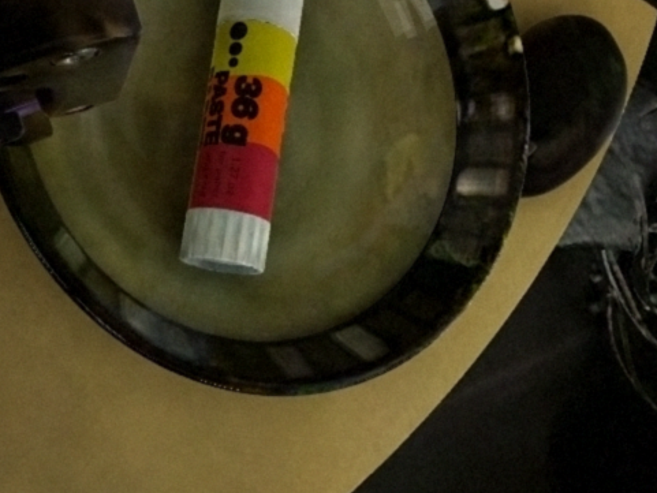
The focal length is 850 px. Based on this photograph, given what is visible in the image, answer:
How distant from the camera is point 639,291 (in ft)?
4.94

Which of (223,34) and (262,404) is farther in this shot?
(262,404)

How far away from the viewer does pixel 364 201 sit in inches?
13.39

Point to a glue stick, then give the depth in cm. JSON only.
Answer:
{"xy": [241, 55], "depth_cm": 28.9}

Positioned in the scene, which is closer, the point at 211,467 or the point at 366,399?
the point at 211,467

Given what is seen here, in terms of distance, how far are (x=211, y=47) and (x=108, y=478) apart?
16.2 cm

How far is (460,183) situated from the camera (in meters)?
0.33

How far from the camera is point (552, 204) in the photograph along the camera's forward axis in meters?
0.41

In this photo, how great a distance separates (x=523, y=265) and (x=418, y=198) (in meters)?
0.09

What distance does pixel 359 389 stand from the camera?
1.153ft

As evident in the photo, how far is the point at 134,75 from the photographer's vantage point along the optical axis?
0.30 m

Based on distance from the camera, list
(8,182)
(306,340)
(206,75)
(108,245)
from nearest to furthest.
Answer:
1. (8,182)
2. (108,245)
3. (306,340)
4. (206,75)

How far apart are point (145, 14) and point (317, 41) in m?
0.07

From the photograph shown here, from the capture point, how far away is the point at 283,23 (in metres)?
0.29

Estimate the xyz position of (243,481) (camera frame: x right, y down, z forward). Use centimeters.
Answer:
(-3.2, 9.0, 32.3)

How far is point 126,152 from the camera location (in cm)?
30.0

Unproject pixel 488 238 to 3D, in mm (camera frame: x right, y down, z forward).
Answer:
(59, -3, 319)

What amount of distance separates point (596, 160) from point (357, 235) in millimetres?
157
